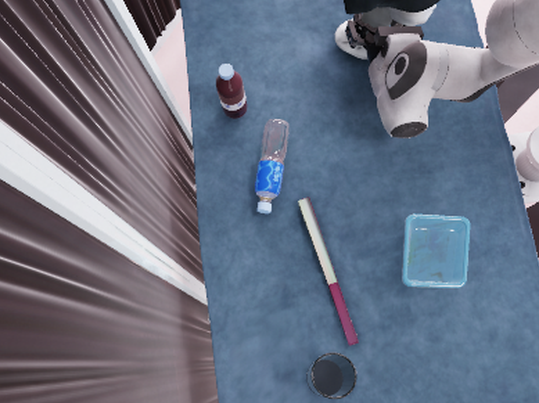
the long thin red bar z-depth	101.2 cm
the dark pen holder range from camera	96.3 cm
the dark pen holder physical width	9.0 cm
depth of the clear plastic bottle at pixel [269, 187]	100.9 cm
